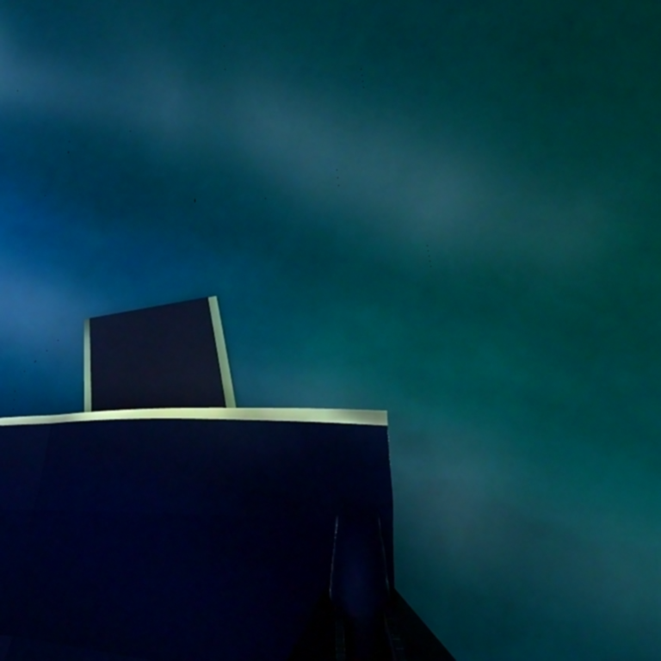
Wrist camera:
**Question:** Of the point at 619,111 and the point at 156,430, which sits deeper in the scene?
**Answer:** the point at 619,111

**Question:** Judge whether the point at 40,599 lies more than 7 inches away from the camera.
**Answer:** no

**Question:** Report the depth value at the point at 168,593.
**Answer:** approximately 4.0 inches

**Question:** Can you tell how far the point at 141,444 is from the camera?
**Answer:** approximately 4.5 inches

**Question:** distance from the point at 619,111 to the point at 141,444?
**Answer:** approximately 11.4 inches

